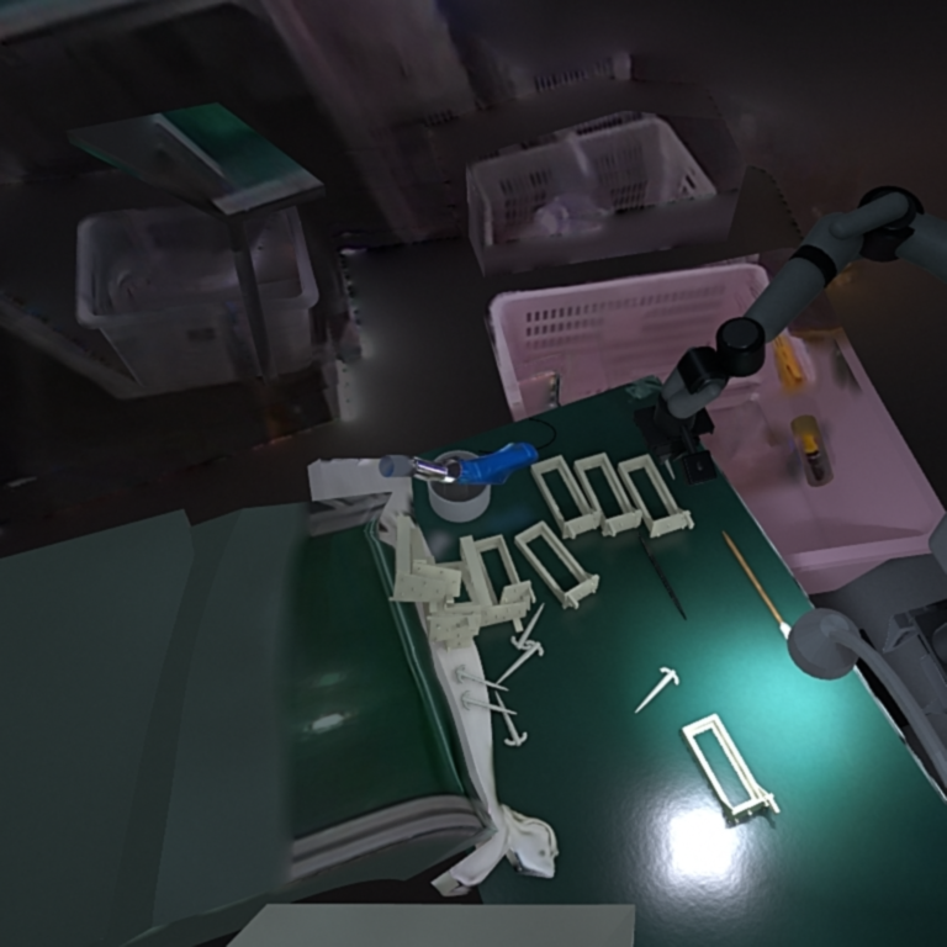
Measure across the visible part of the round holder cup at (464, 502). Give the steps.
Physical size ≈ 8.8 cm
Endpoints: (430, 500), (488, 504)
Size in the image = √((488 − 430)² + (504 − 500)²) = 58 px
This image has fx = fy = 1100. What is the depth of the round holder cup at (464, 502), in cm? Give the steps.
Depth = focal length × physical size / size in the image = 1100 × 8.8 / 58 = 166.9 cm
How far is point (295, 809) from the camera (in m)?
1.32
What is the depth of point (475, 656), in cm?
154.1
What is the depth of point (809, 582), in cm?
204.8
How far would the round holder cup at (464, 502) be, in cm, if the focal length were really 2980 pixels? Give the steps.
Depth = focal length × physical size / size in the image = 2980 × 8.8 / 58 = 452.1 cm
